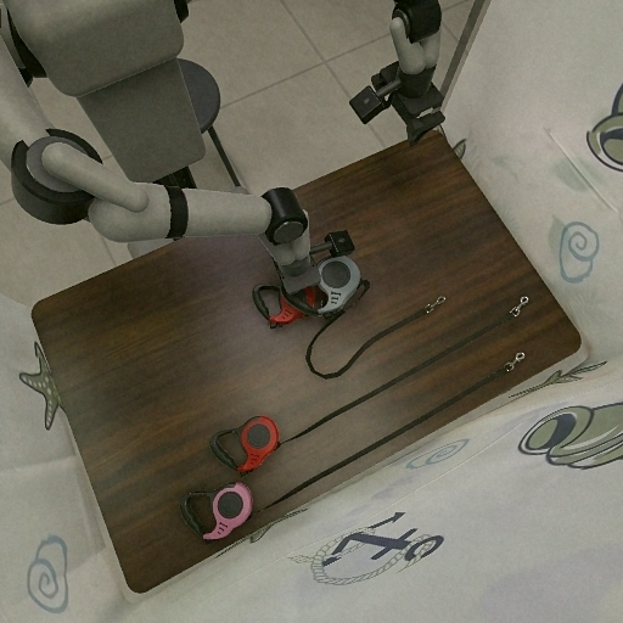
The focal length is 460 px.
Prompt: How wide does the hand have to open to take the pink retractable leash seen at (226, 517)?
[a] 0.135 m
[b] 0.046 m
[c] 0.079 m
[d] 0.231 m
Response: [c] 0.079 m

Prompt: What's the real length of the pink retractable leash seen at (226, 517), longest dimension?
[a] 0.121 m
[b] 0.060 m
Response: [a] 0.121 m

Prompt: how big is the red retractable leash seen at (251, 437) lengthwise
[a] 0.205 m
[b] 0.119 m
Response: [b] 0.119 m

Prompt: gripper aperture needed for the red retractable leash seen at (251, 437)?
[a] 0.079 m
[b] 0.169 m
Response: [a] 0.079 m

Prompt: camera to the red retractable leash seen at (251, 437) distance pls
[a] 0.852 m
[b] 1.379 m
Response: [a] 0.852 m

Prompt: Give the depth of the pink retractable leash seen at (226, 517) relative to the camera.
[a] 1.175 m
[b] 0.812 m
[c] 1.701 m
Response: [b] 0.812 m

